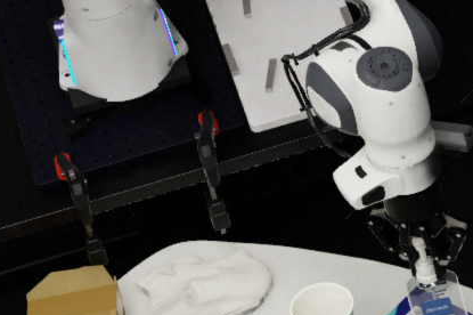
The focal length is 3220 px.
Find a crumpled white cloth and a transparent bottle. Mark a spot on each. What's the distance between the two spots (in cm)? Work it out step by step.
Crumpled white cloth: at (209, 300), depth ~ 447.3 cm
Transparent bottle: at (446, 300), depth ~ 415.5 cm
Difference across the image ~ 33.8 cm
Depth difference = 447.3 - 415.5 = 31.8 cm
Distance = sqrt(difference across the image**2 + depth difference**2) = sqrt(33.8**2 + 31.8**2) = 46.4 cm
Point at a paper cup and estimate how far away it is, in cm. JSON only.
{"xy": [320, 299], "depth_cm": 435.3}
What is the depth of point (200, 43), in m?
4.64
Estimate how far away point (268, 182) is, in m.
5.60
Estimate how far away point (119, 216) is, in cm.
558.8
